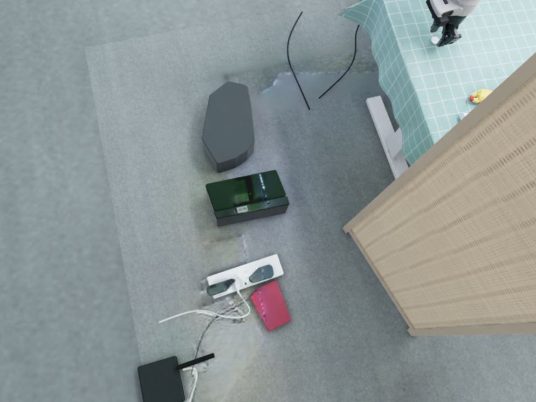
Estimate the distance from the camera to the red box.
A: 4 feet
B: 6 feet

B: 6 feet

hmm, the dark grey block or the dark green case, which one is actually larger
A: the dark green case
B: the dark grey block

B: the dark grey block

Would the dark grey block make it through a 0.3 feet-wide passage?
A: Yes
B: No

B: No

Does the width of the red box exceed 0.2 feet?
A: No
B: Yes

B: Yes

